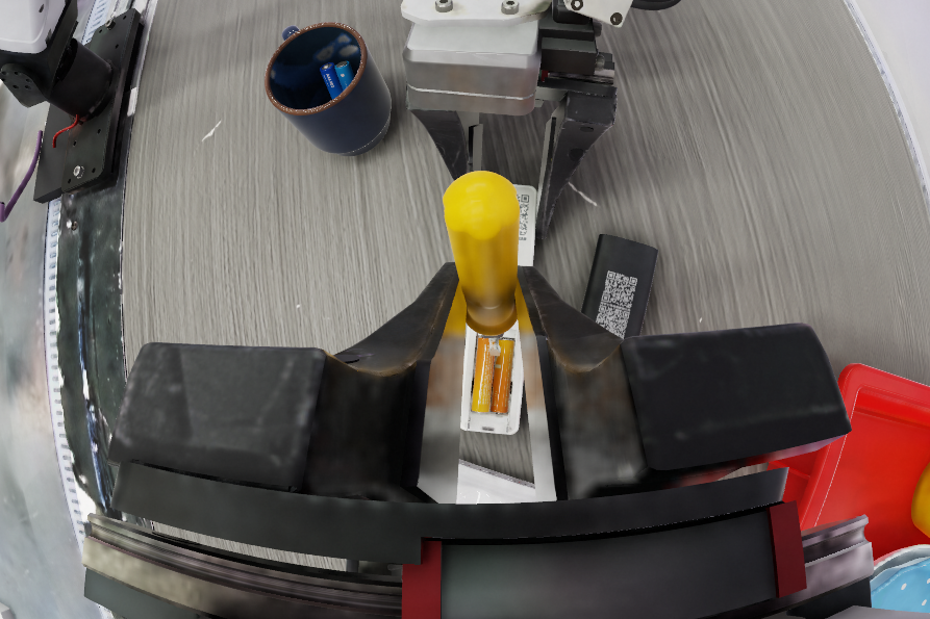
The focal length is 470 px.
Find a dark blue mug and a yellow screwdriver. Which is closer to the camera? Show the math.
Dark blue mug: at (294, 72), depth: about 26.8 cm
Yellow screwdriver: at (486, 262), depth: about 10.3 cm
Depths: 10.3 < 26.8
Answer: yellow screwdriver
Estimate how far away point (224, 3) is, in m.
0.358
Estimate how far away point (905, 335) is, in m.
0.254
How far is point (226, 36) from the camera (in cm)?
34.9
